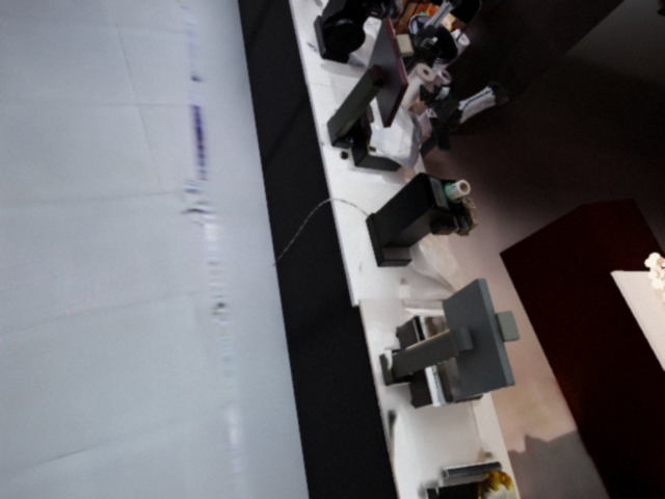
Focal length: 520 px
### Along the optical axis, what's the offset from the black machine seen at [400, 224] to pixel [530, 311], in m?
~1.59 metres

### Pixel [281, 150] is how far from the camera, in m?
~2.97 metres

### Report the depth difference of pixel [324, 248] with respect to the grey rectangular panel seen at [472, 347]. (in m)
~0.74 metres

### What's the camera depth reading for pixel [585, 227], in m?
~3.31 metres

### I want to know how far pixel [319, 329] is from the camera. (in m)
~2.47 metres

### Give the depth of pixel [381, 163] relative to the camera. (in m)
~2.48 metres

### Tell me the distance from the viewpoint to pixel [420, 353]. (in m)
~1.87 metres

